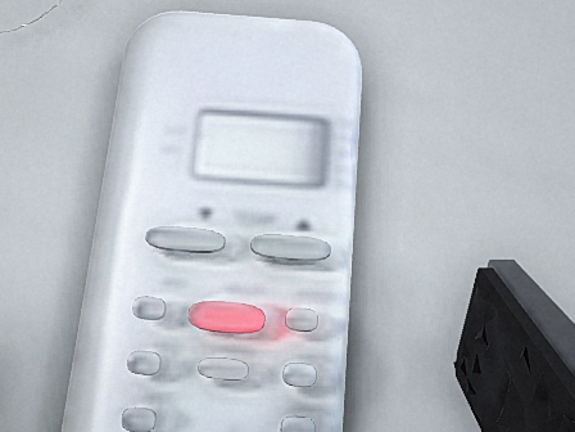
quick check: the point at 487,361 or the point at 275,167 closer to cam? The point at 487,361.
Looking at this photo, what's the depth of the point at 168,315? 10.2 cm.
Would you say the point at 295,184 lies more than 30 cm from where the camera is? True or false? False.
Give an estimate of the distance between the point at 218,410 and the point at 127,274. 3.1 cm.
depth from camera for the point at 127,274 10.4 cm.
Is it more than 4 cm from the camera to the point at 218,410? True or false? True.
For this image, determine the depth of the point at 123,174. 11.0 cm.
